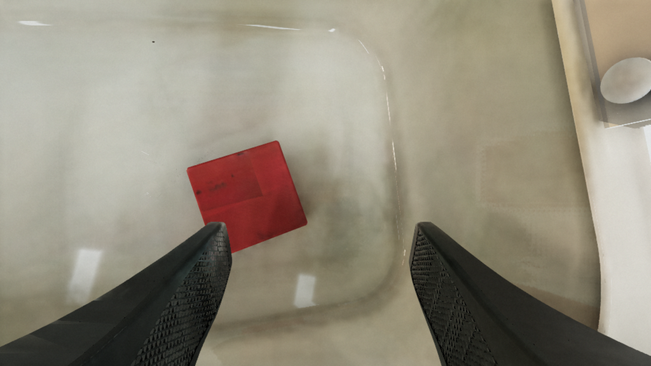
Input: Identify whichever of pixel (178, 363) and the red block at (269, 212) lies farther from the camera.
Output: the red block at (269, 212)
Input: What's the camera's distance to pixel (440, 46)? Measure in mm.
Output: 155 millimeters
Input: If I drew a straight line from pixel (377, 328) to the red block at (269, 212), how long would it be? Measure in mm.
Output: 100 millimeters
Input: Could you estimate how far pixel (53, 2) is from the camera? Measure in mm.
Output: 172 millimeters
